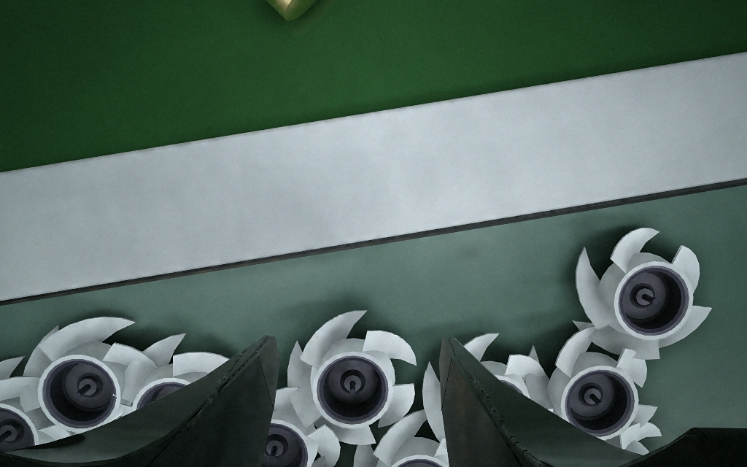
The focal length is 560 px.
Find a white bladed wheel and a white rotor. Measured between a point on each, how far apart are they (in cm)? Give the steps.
White bladed wheel: pixel (341, 384), depth ~ 18.3 cm
White rotor: pixel (70, 368), depth ~ 18.0 cm
Difference in the image plane ~ 8.6 cm
Depth difference = 18.3 - 18.0 = 0.3 cm
Straight-line distance = sqrt(difference in the image plane**2 + depth difference**2) = sqrt(8.6**2 + 0.3**2) = 8.6 cm
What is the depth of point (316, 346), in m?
0.178
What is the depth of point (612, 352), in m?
0.185
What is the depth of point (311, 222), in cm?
18.6
